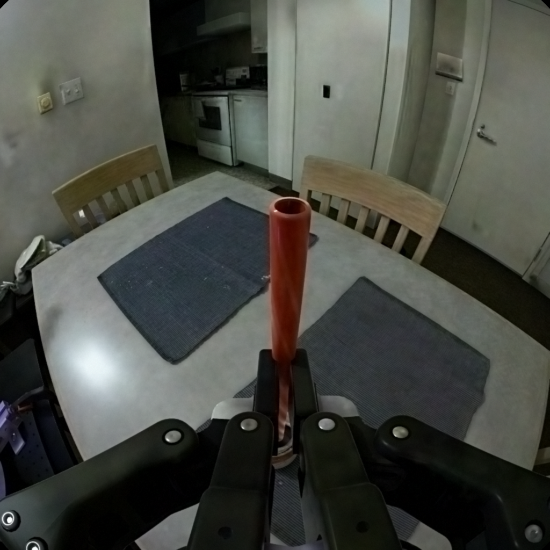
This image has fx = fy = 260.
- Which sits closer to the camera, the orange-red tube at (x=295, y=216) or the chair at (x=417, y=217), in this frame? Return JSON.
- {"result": "orange-red tube"}
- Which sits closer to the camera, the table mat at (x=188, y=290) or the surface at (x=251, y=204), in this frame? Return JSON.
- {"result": "table mat at (x=188, y=290)"}
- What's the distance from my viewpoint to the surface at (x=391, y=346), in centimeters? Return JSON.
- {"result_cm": 41.0}
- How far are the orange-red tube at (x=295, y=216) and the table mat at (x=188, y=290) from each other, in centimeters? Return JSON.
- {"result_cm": 48.8}
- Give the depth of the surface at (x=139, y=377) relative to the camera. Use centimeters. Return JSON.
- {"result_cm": 36.9}
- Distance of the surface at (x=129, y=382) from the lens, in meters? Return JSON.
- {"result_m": 0.361}
